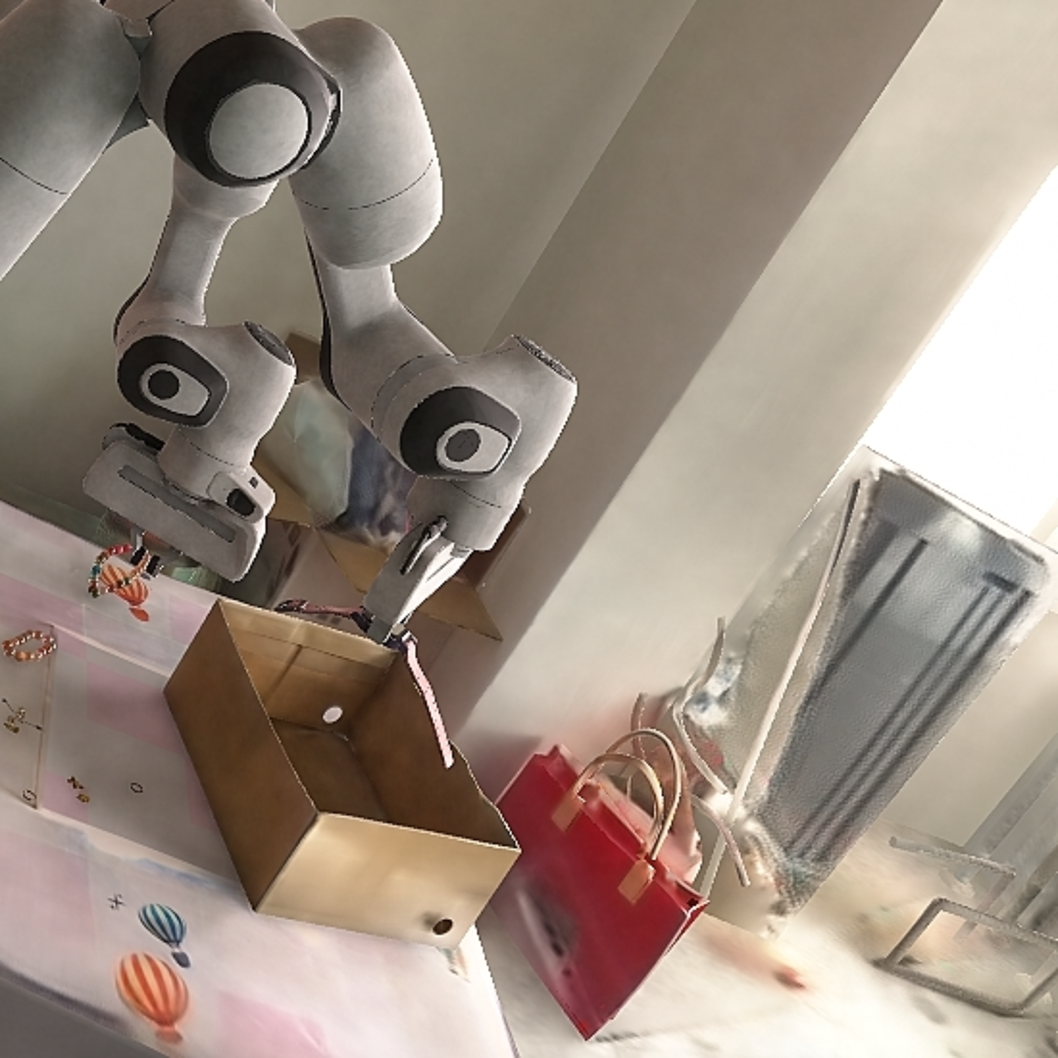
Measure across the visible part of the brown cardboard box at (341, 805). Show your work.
Real size ≈ 38.6 cm
Opposite edges: (216, 600), (428, 946)
Size in the image = √((428 - 216)² + (946 - 600)²) = 406 px
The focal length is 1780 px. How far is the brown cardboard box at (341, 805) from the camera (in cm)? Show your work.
Distance from the camera = focal length · real size / size in the image = 1780 · 38.6 / 406 = 169.2 cm
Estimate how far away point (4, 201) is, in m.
1.16
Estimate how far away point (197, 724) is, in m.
1.72
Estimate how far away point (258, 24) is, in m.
1.15
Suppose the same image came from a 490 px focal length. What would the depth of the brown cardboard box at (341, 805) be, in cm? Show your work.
Distance from the camera = focal length · real size / size in the image = 490 · 38.6 / 406 = 46.6 cm
